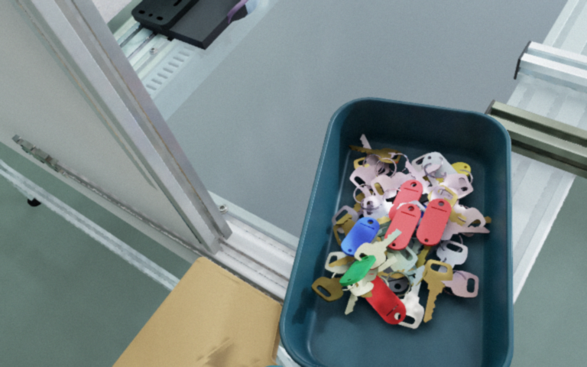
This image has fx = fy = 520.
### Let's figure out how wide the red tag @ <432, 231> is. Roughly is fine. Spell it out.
two centimetres

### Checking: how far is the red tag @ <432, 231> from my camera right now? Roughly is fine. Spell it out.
forty-five centimetres

